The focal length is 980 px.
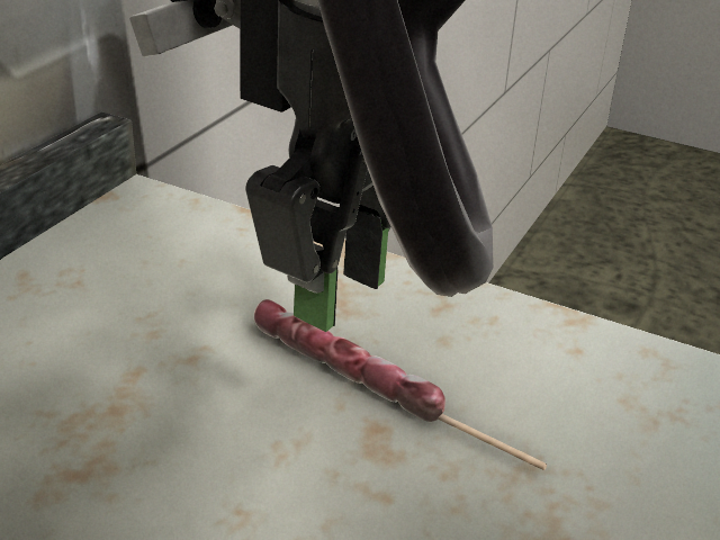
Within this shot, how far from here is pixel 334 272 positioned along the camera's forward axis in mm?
508

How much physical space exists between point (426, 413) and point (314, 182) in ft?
0.61

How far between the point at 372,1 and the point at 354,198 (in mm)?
252

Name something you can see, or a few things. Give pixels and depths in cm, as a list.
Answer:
- meat skewer (343, 354): 60.9 cm

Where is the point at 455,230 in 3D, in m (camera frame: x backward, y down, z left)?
(-0.277, -0.011, -0.027)

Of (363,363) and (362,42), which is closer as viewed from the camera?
(362,42)

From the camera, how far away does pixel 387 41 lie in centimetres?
24.0

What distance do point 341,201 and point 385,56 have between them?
0.24 m

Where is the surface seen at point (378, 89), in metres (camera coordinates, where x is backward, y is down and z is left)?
(-0.243, -0.045, -0.005)

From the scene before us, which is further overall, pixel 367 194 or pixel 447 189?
pixel 367 194

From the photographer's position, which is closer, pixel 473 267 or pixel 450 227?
pixel 450 227

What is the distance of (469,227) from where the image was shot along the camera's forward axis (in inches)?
11.38

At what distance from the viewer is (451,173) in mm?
390

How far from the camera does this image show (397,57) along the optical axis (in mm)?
243

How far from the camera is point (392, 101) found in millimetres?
246

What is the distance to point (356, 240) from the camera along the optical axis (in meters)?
0.55

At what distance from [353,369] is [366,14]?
0.39 meters

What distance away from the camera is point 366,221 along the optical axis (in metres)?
0.54
